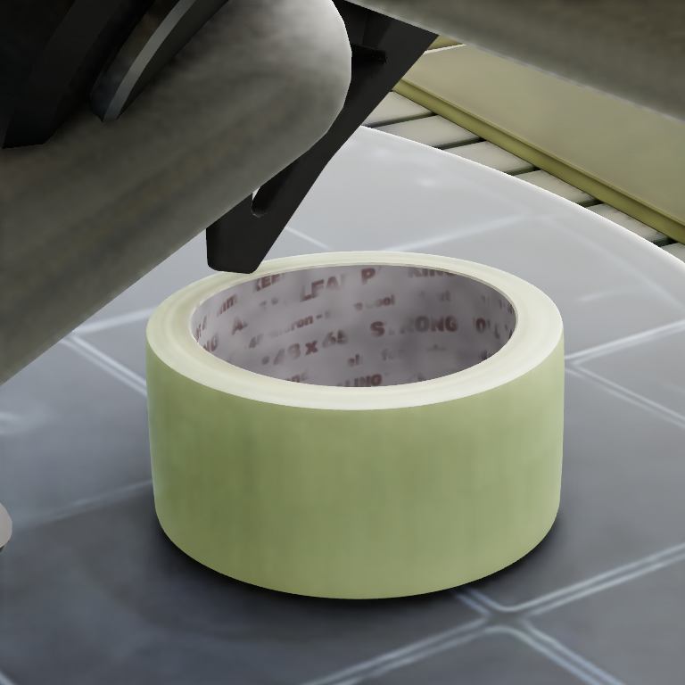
1. Note to self: check how much farther the point at 222,553 is from the camera than the point at 109,14. Give it in cm. Use a full sentence.
How much farther the point at 222,553 is than the point at 109,14 from the camera: 27 cm.
2. Range to the point at 286,330? Give it in cm. Use a full sentence.
From the lens, the point at 286,330 is about 54 cm away.
3. Work out which of the point at 674,162 and the yellow green tape roll near 310,462 is closer to the camera. Use a full sentence.
Of the two, the point at 674,162 and the yellow green tape roll near 310,462, the one nearest the camera is the yellow green tape roll near 310,462.
4. How far from the point at 674,162 is the yellow green tape roll near 310,462? Give it in cm. Use a full sentence.
Measured point to point, the yellow green tape roll near 310,462 and the point at 674,162 are 204 cm apart.
5. Let me know whether the point at 263,623 is farther from the camera than 100 cm. Return a boolean.
false
6. Give the depth of the point at 666,458 relative to the camera. Give it in cm. Use a full sentence.
From where the picture was taken, the point at 666,458 is about 54 cm away.
7. please estimate depth for the point at 612,5
Give it in cm. Tell me briefly.
The point at 612,5 sits 14 cm from the camera.
